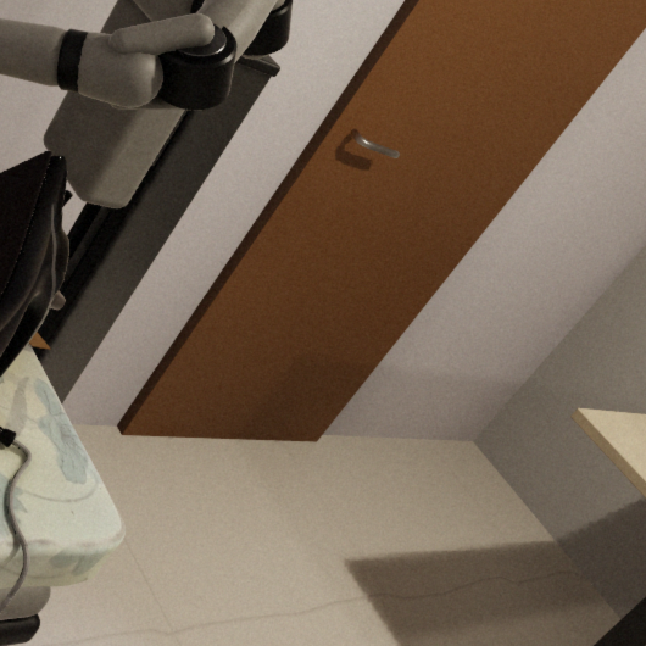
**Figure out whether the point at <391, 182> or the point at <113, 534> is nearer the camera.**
The point at <113, 534>

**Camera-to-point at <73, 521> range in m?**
Approx. 1.02 m

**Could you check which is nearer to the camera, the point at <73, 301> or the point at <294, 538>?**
The point at <73, 301>

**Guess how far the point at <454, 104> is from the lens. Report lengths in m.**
Approx. 2.58 m

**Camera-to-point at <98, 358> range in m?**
Approx. 2.57 m

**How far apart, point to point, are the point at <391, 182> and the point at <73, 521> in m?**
Approx. 1.78 m

